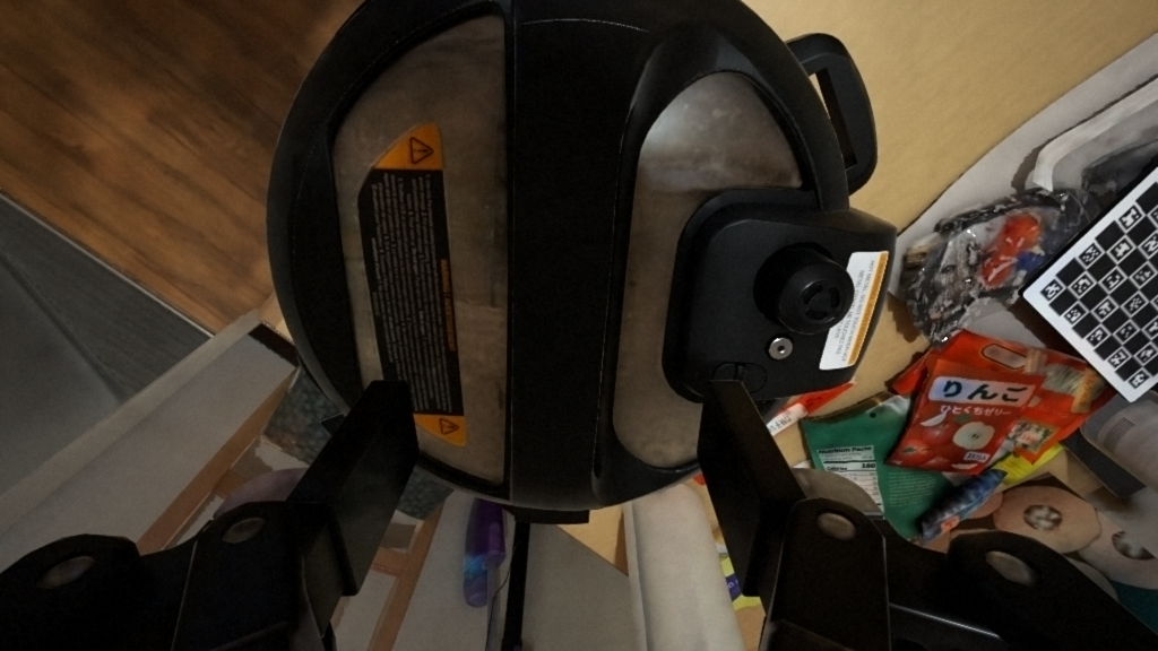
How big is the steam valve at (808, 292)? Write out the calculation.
Real span ≈ 3.3 cm
Edge pixels: (768, 262), (843, 318)
Span in pixels = √((843 - 768)² + (318 - 262)²) = 94 px
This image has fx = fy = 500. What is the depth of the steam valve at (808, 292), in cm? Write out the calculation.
Distance = focal length · real span / span in pixels = 500 · 3.3 / 94 = 17.6 cm
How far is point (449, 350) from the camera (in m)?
0.213
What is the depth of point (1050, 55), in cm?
41.3
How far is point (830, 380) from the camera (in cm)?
21.8
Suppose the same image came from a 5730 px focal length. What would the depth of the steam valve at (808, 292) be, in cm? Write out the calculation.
Distance = focal length · real span / span in pixels = 5730 · 3.3 / 94 = 201.2 cm
